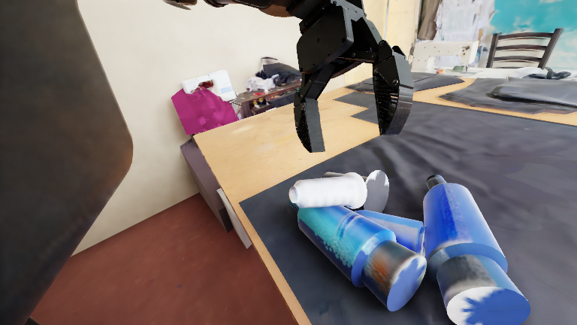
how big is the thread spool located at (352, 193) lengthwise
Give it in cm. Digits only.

12.3

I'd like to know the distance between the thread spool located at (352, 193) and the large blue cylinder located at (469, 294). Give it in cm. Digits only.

17.2

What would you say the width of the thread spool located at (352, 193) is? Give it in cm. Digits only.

4.3

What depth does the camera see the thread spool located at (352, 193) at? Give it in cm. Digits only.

35.8

